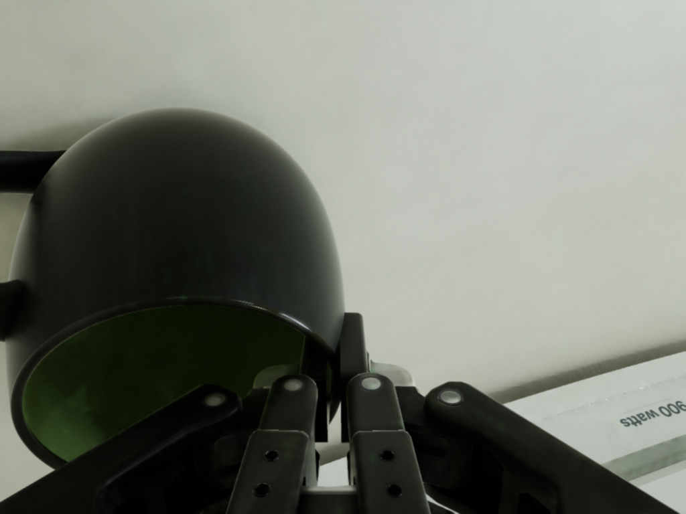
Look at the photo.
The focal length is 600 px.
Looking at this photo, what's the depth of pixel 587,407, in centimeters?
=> approx. 39.0 cm
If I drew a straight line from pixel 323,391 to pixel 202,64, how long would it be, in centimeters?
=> approx. 13.9 cm
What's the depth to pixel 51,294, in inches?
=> approx. 5.7 in
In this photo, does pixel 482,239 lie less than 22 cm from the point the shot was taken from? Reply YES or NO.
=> NO
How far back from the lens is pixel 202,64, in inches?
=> approx. 9.0 in
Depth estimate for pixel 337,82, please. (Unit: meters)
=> approx. 0.251 m
